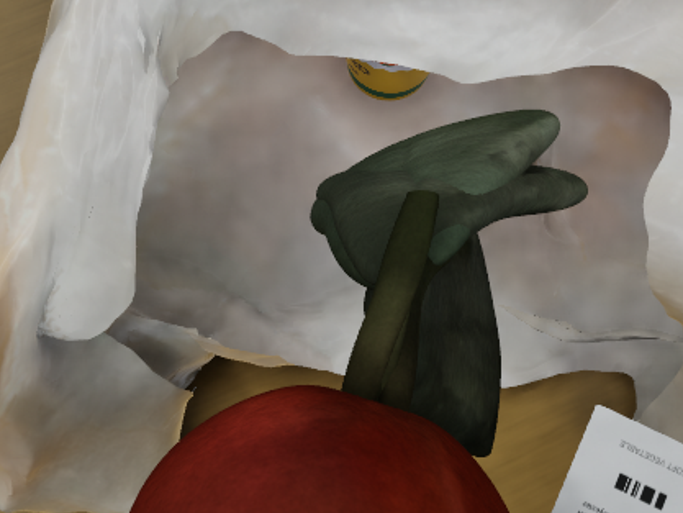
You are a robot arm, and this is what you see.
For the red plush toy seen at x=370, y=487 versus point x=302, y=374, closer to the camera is the red plush toy seen at x=370, y=487.
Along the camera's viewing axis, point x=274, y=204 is 40 centimeters out.
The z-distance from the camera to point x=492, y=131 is 24 centimeters.
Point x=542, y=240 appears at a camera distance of 40 centimeters.
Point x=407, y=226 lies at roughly 19 centimeters from the camera.
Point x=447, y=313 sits 24 centimeters from the camera.
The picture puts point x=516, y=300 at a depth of 39 centimeters.
